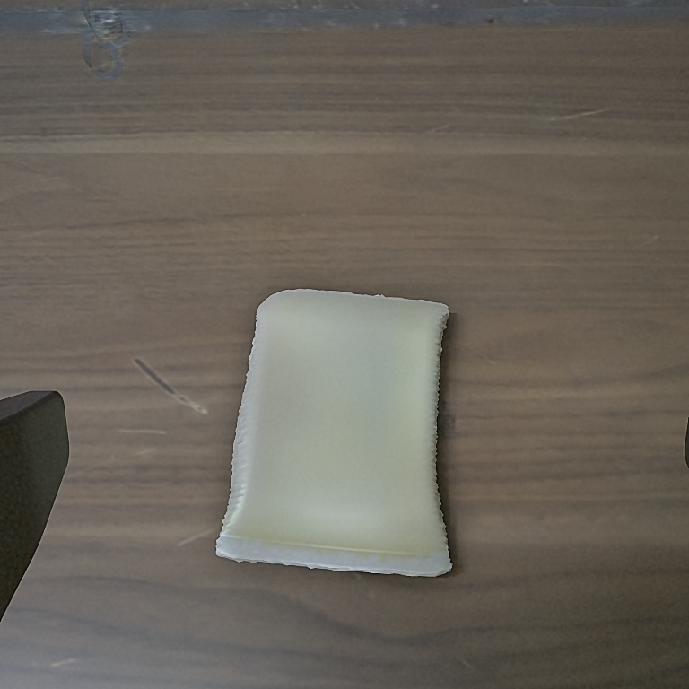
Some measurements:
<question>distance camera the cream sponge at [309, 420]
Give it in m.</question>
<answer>0.30 m</answer>
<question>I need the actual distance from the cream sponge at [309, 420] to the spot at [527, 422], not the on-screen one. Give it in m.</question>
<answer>0.08 m</answer>
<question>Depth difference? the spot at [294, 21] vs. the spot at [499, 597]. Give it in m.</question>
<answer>0.12 m</answer>
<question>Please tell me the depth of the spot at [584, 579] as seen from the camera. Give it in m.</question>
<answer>0.29 m</answer>
